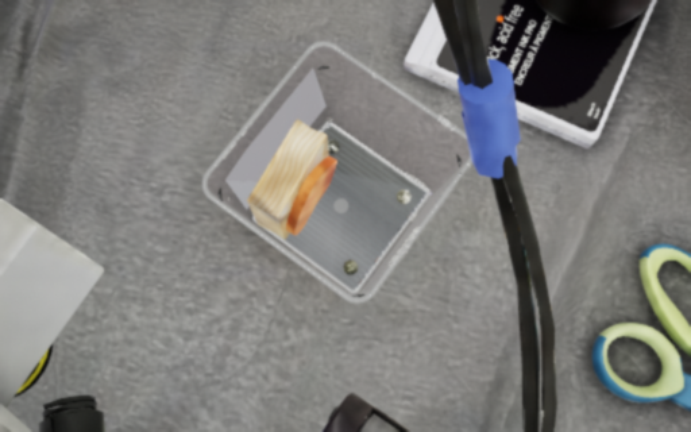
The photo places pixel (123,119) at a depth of 47 cm.
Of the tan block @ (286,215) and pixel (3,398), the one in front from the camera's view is pixel (3,398).
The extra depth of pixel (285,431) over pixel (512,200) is 25 cm.
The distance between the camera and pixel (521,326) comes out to 20 cm.
